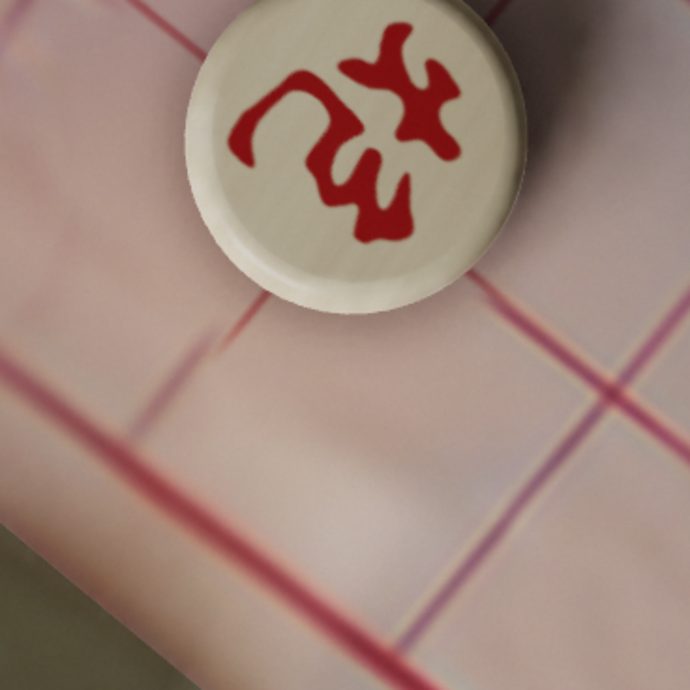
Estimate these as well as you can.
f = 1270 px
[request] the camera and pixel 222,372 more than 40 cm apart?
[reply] No.
